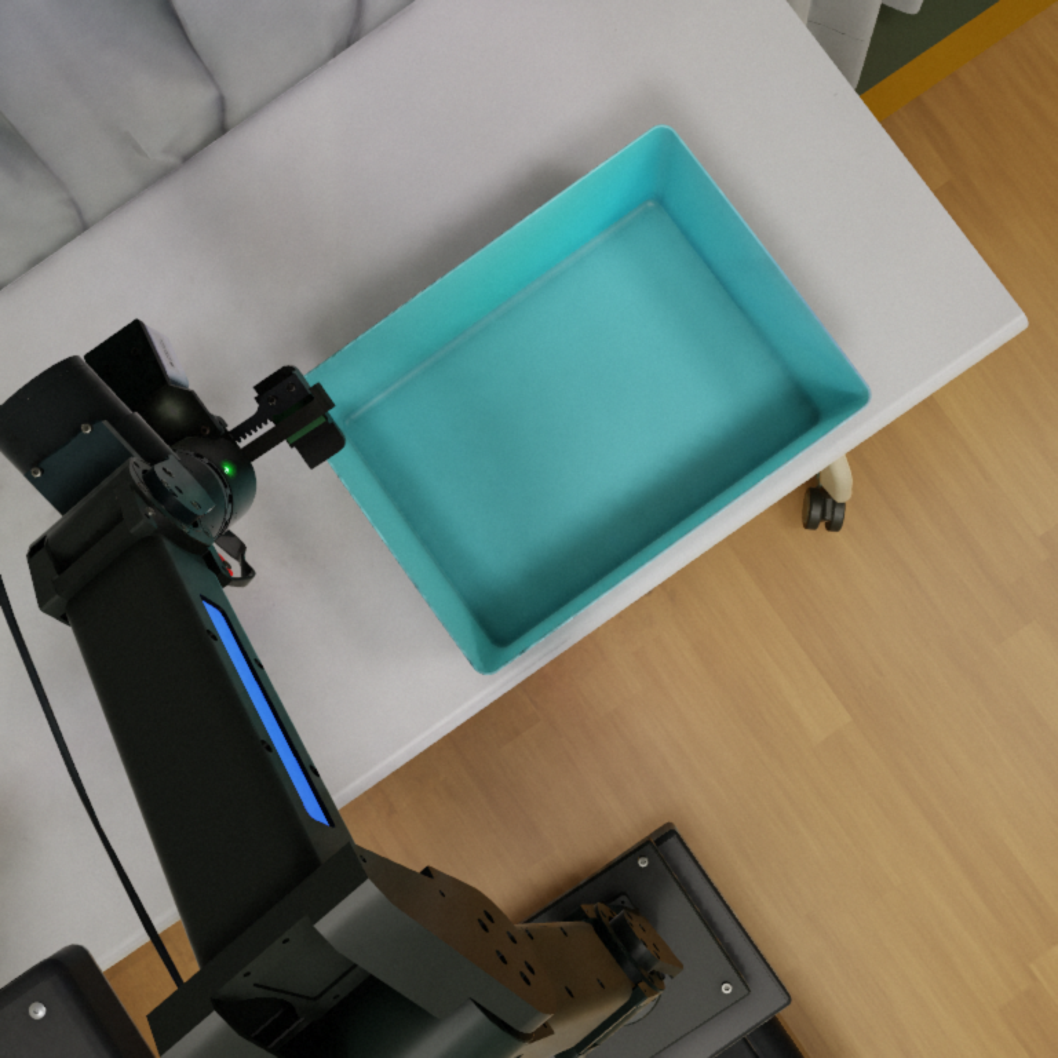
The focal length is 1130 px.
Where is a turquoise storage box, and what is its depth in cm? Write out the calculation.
Location: (605, 449)
Endpoints: (380, 538), (772, 257)
Size in the image = √((772 - 380)² + (538 - 257)²) = 482 px
True size ≈ 34.6 cm
Depth = focal length · true size / size in the image = 1130 · 34.6 / 482 = 81.1 cm
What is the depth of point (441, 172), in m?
0.909
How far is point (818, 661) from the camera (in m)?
1.585
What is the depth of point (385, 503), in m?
0.857
